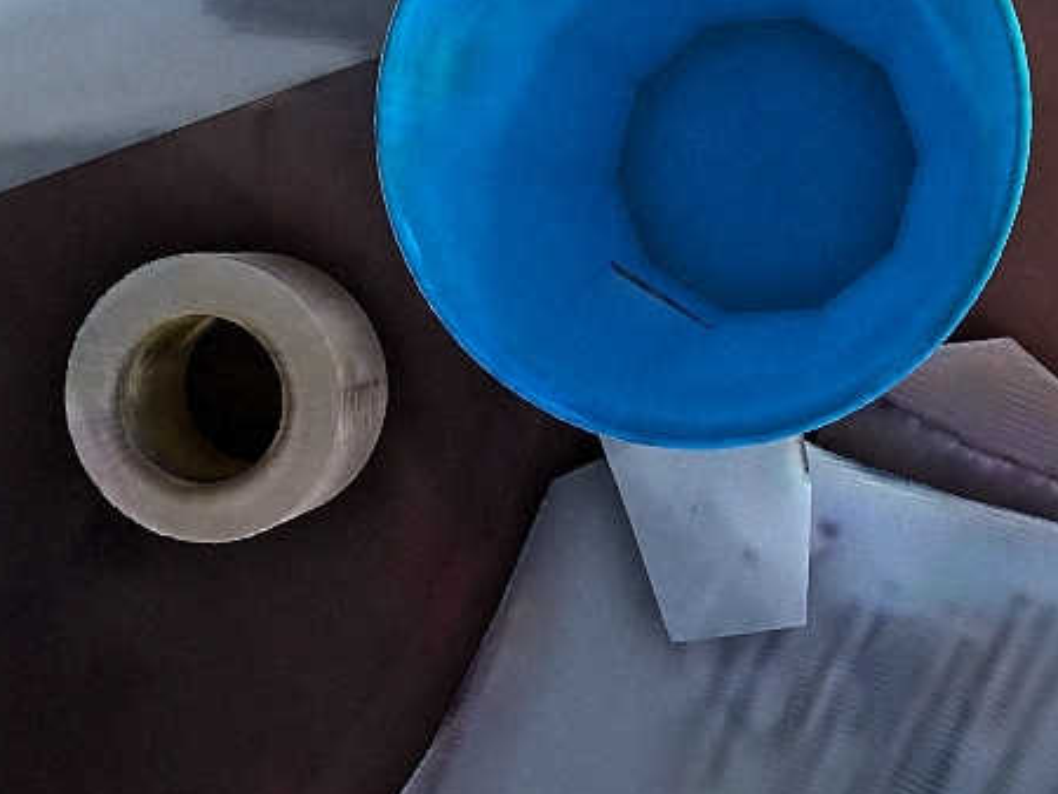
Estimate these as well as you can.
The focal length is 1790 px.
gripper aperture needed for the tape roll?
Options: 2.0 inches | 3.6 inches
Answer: 2.0 inches
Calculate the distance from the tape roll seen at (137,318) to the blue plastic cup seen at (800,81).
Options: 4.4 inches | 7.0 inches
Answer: 4.4 inches
